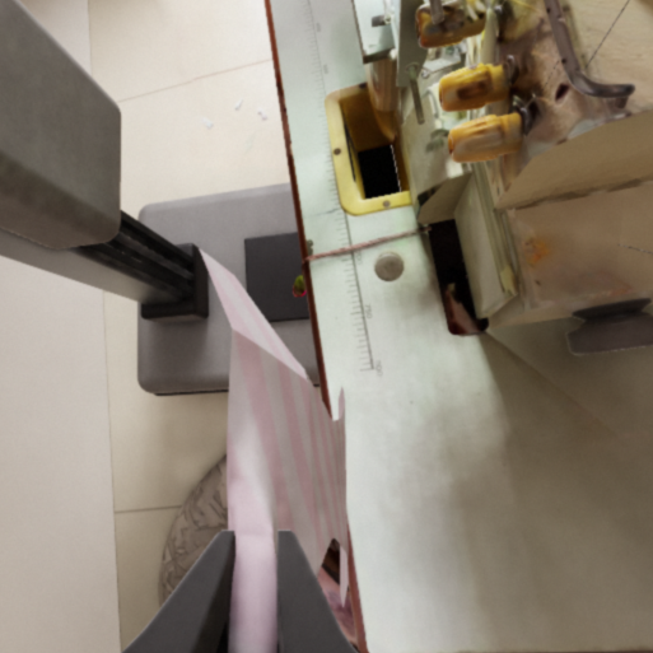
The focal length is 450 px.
In the pointing direction, the distance still to close between the jaws and the dark grey knob at pixel [607, 325] is 20.9 centimeters.
Horizontally, the dark grey knob at pixel [607, 325] is offset from the gripper to the right.
